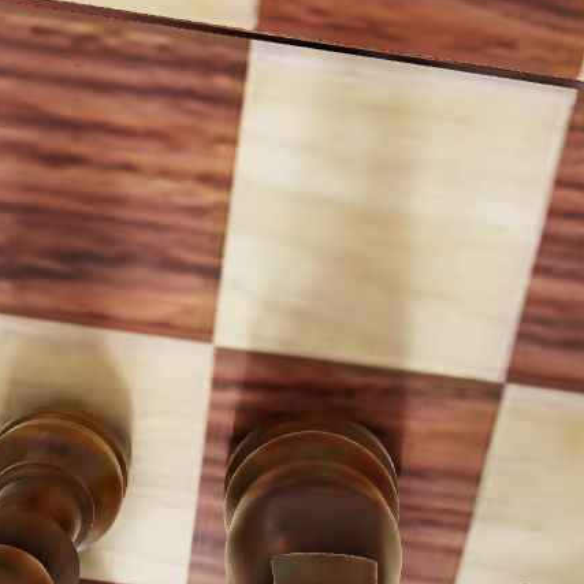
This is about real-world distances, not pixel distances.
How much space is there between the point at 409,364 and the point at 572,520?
26 millimetres

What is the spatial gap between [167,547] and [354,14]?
0.194 ft

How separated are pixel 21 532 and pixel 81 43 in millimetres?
44

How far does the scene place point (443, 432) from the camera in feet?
0.314

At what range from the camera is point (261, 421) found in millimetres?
95

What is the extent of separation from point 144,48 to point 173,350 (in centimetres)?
3.0

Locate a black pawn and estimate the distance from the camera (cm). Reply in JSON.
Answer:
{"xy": [30, 471], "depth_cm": 8.6}

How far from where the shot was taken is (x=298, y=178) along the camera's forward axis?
0.088 m

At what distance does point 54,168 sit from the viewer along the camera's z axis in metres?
0.087

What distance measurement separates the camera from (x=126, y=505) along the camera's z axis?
0.098 meters

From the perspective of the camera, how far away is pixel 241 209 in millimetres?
89

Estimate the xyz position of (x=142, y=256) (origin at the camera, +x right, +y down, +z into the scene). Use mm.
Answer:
(-15, -3, 90)

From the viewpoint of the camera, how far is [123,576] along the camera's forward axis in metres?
0.101

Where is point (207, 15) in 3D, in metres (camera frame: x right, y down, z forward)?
(-0.008, -0.025, 0.083)

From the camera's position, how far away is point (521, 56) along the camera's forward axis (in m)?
0.085
